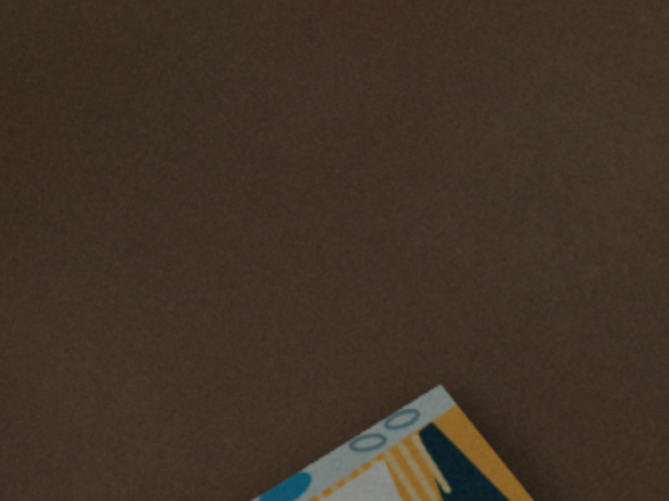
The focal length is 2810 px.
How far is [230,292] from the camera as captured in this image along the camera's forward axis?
138.1 centimetres

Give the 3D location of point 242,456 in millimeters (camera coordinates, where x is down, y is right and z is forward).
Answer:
(97, -43, 1329)

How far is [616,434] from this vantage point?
1.33m

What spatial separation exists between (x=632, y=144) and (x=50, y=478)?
0.34 meters

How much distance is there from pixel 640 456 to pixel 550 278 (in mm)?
109

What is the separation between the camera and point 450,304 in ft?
4.52

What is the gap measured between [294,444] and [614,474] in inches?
5.99

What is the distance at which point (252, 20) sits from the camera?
58.15 inches

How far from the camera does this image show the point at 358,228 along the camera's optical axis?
4.601 feet

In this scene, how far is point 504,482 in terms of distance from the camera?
4.230 ft

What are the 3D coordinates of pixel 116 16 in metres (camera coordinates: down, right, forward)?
(-0.122, -0.114, 1.478)

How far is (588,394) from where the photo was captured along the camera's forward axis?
1.35 metres

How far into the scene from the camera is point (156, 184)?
55.82 inches

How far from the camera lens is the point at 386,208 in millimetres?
1409

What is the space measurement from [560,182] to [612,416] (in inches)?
5.48

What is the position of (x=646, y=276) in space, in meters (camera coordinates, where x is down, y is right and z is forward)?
(0.013, 0.154, 1.386)
